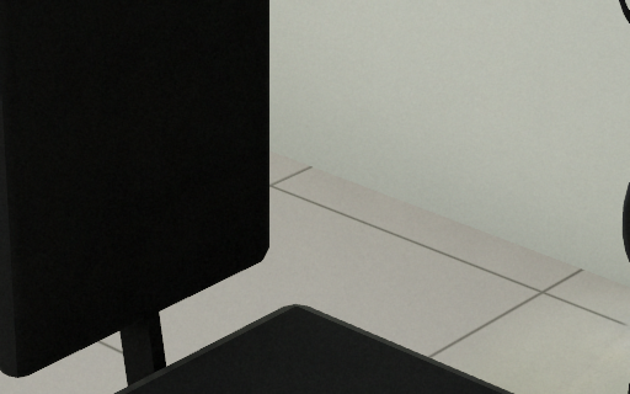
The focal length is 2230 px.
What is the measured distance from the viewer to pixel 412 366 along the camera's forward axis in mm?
2455

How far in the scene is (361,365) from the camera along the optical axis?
2456 millimetres

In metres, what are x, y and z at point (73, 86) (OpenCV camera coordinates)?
(-0.245, -0.111, 2.254)

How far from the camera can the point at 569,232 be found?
367.8cm

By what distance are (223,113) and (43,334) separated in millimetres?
319

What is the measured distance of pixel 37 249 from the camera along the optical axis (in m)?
2.283

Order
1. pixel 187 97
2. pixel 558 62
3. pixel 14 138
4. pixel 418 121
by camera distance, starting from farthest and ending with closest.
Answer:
pixel 418 121 → pixel 558 62 → pixel 187 97 → pixel 14 138

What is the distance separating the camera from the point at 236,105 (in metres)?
2.457

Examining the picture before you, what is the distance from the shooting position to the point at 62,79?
223.9 cm

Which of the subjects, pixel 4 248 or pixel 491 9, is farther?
pixel 491 9

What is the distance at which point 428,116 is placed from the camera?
3.807 meters

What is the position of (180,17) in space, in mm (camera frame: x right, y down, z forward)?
(-142, -188, 2345)

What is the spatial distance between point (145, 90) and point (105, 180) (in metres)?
0.103

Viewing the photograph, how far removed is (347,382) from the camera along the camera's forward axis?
2.421 m

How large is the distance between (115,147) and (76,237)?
0.334 feet

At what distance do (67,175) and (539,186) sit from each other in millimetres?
1538

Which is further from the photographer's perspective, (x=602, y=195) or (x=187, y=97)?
(x=602, y=195)

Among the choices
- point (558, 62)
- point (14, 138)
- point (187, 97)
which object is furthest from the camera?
point (558, 62)

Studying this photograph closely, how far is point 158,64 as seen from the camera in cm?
234.1

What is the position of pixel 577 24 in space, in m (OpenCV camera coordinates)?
(0.416, -0.274, 3.529)

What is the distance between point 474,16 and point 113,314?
1.418m

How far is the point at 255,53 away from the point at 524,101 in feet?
4.154
